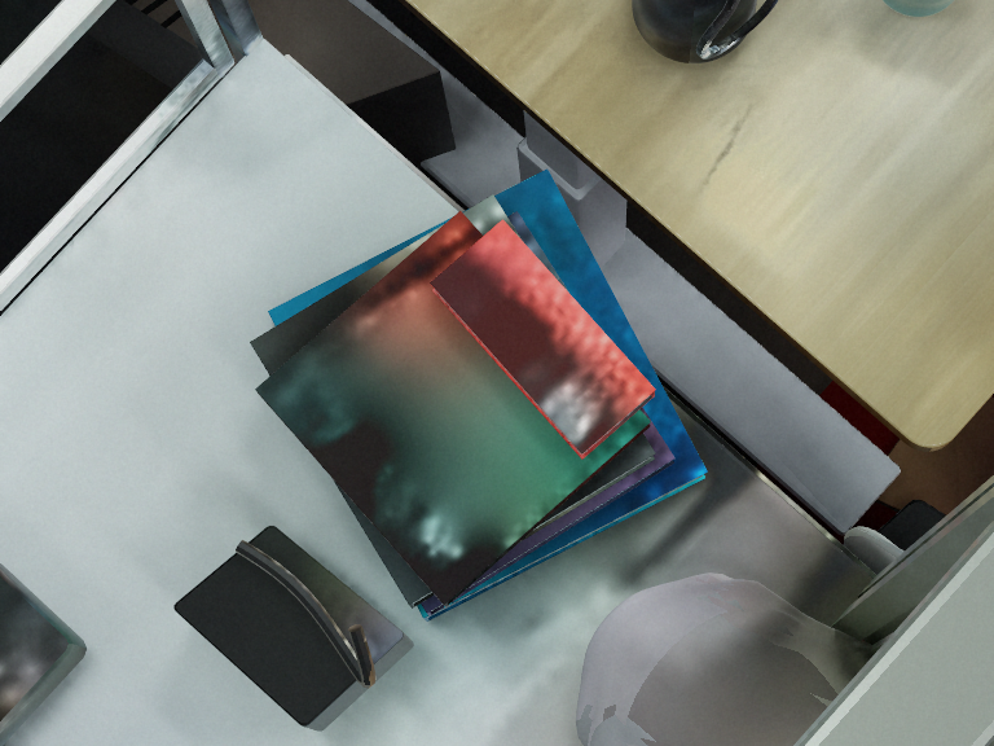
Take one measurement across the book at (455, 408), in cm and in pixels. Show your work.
Physical span ≈ 18.0 cm
Opposite edges: (358, 298), (549, 515)
Span in the image = √((549 − 358)² + (515 − 298)²) = 289 px
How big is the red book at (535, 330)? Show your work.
Physical span ≈ 14.4 cm
Opposite edges: (464, 251), (620, 426)
Span in the image = √((620 − 464)² + (426 − 251)²) = 234 px
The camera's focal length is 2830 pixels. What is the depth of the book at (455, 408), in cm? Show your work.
Depth = focal length × physical span ÷ span in the image = 2830 × 18.0 ÷ 289 = 176.3 cm
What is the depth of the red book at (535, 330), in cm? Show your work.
Depth = focal length × physical span ÷ span in the image = 2830 × 14.4 ÷ 234 = 174.2 cm
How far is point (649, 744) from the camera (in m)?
1.72
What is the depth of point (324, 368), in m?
1.76
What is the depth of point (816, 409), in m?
2.62
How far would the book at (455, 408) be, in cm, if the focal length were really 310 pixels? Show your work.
Depth = focal length × physical span ÷ span in the image = 310 × 18.0 ÷ 289 = 19.3 cm
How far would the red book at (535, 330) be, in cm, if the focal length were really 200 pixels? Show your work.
Depth = focal length × physical span ÷ span in the image = 200 × 14.4 ÷ 234 = 12.3 cm
